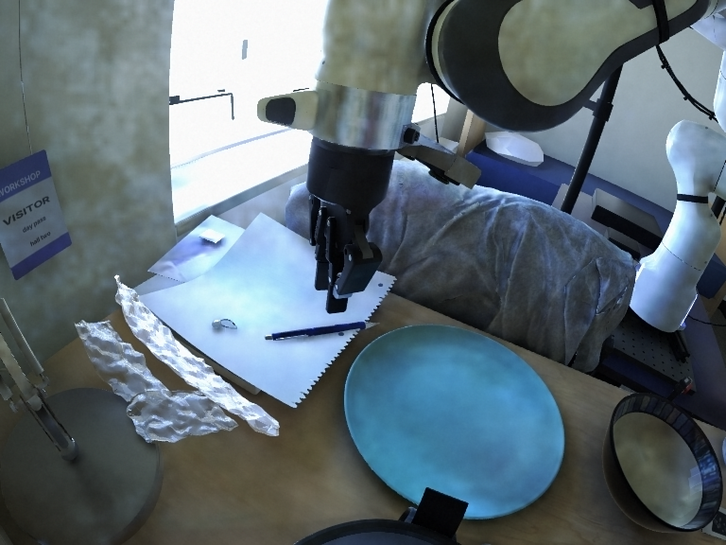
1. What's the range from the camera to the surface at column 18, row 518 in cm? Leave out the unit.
17
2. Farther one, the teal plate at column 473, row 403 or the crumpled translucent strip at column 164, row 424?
teal plate
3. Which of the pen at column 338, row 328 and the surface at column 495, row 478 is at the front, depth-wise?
surface at column 495, row 478
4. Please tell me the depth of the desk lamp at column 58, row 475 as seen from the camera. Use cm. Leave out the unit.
22
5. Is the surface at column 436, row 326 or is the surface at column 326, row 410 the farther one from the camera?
surface at column 436, row 326
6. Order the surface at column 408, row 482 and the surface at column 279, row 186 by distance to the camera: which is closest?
surface at column 408, row 482
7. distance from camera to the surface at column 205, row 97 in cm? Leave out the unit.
79
